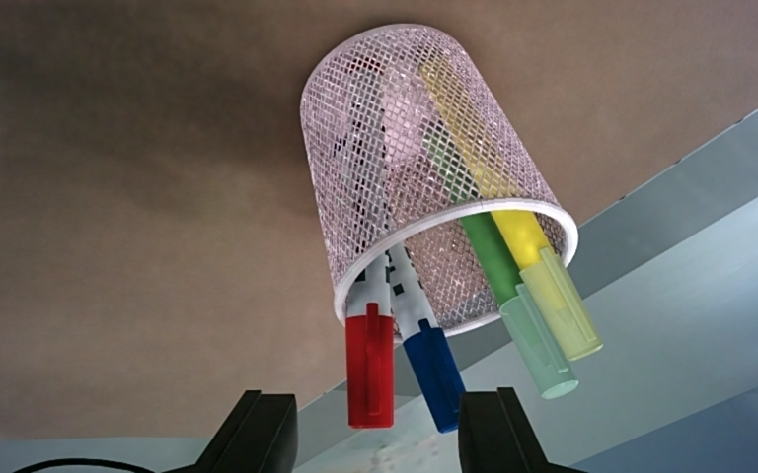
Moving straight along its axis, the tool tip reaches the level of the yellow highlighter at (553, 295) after 36 millimeters.
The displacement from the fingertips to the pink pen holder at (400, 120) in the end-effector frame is 4 millimeters right, 94 millimeters up and 104 millimeters forward.
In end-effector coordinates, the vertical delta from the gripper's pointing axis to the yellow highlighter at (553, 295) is 29 millimeters up.
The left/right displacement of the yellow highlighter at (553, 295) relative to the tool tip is 60 millimeters right.
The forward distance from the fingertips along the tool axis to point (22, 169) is 65 millimeters.
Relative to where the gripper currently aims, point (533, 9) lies 59 millimeters right and 138 millimeters up.
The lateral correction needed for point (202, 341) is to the left.
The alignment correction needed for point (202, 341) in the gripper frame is 132 millimeters left and 47 millimeters down.
